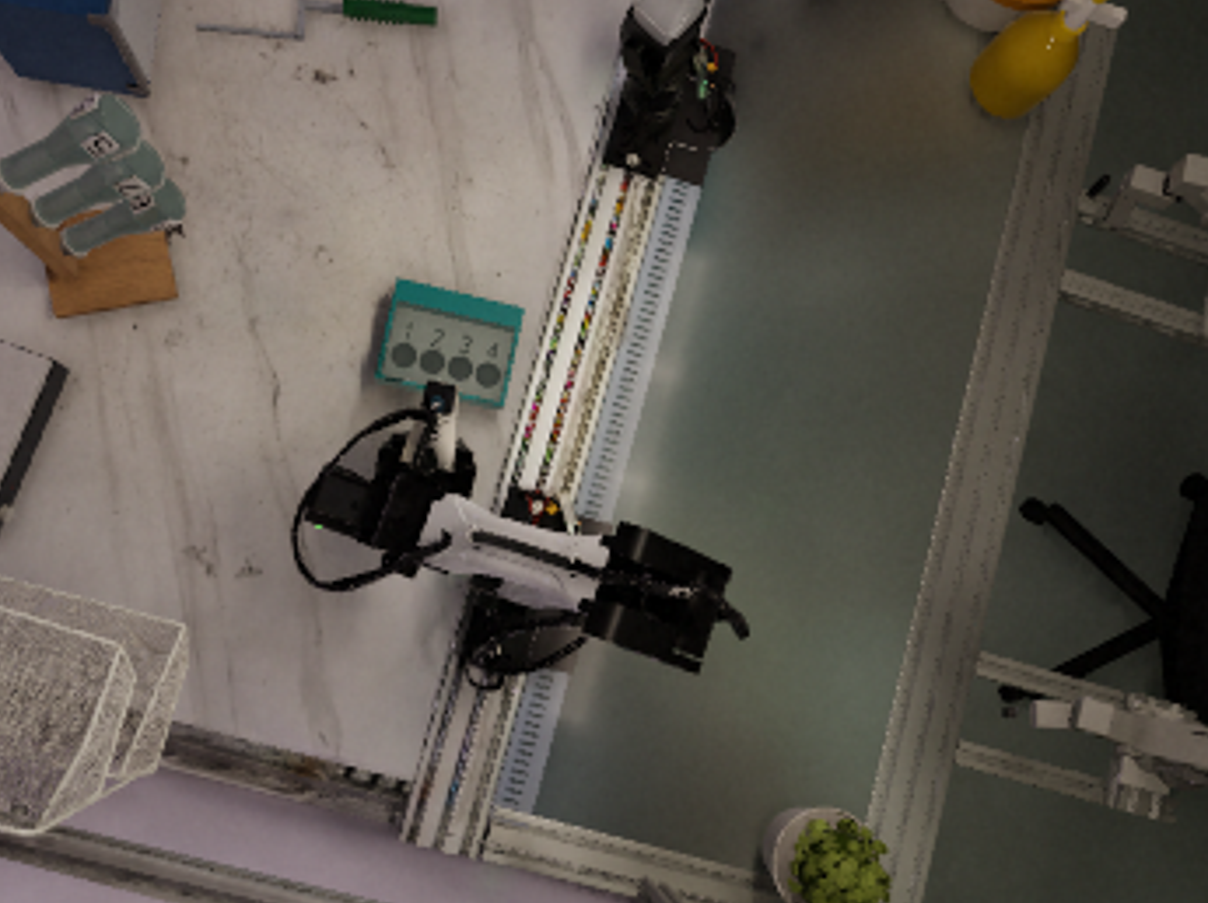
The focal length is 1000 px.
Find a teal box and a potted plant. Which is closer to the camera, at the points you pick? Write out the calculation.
Teal box: at (435, 351), depth ≈ 111.4 cm
Potted plant: at (845, 869), depth ≈ 100.3 cm
Comparison: 100.3 < 111.4
Answer: potted plant
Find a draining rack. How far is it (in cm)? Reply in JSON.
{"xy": [78, 288], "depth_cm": 109.3}
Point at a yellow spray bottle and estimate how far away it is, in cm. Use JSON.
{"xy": [1038, 57], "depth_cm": 116.7}
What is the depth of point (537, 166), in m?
1.189
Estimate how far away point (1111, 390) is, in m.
2.105
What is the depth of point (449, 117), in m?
1.179
